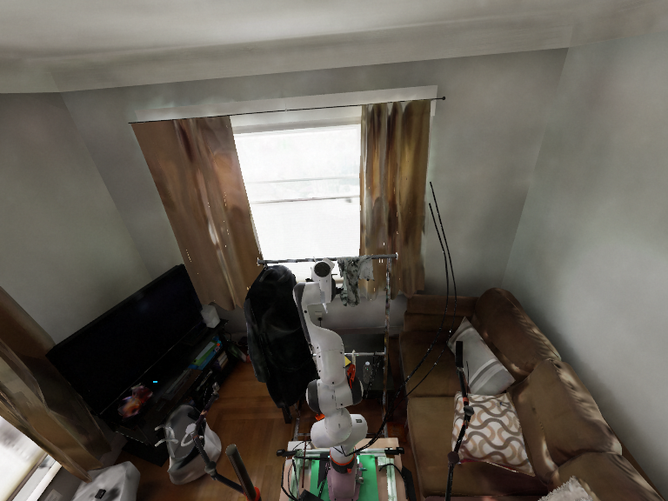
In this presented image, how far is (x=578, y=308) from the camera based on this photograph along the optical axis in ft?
6.042

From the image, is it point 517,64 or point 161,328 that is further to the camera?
point 161,328

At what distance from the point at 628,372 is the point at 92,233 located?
3.621 meters

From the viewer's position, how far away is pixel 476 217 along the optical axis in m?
2.408

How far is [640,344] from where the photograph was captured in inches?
57.46

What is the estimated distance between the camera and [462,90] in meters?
1.930

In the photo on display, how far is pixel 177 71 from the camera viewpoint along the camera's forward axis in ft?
6.195

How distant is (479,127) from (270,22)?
1.570 meters

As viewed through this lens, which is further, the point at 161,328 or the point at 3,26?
the point at 161,328

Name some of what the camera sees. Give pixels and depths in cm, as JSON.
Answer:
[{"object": "metal clothes stand", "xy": [388, 283], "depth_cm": 159.0}, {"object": "dark cloth", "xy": [277, 329], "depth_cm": 158.3}, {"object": "grey-green patterned cloth", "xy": [364, 265], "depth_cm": 155.6}]

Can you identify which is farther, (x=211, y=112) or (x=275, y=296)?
(x=211, y=112)

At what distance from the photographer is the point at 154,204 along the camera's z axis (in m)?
2.385

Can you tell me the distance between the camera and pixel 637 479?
1219 millimetres

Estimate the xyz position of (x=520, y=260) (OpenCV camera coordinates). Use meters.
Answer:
(1.621, 0.087, 2.435)

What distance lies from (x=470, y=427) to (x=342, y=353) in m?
1.224

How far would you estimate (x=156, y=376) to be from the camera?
7.313ft

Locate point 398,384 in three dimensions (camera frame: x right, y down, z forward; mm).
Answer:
(607, 1252, 2626)

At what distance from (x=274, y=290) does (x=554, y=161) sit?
2.117 meters
